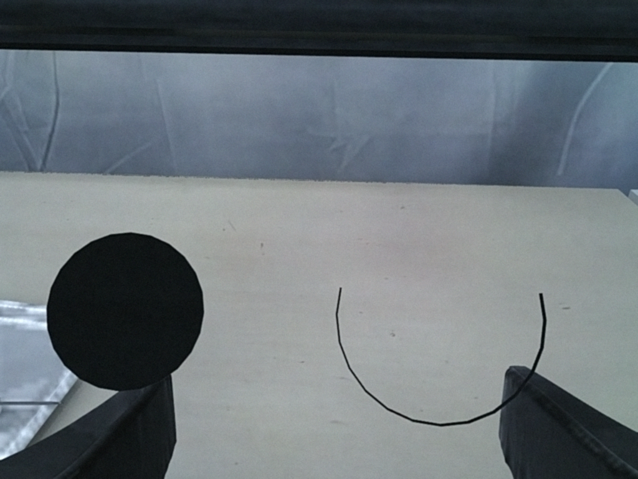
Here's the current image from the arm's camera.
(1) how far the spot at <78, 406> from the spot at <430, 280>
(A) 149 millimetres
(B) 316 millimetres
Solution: B
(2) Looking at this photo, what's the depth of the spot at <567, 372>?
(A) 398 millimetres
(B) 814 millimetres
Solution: A
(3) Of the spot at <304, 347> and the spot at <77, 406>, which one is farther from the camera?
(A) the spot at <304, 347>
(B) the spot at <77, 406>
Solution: A
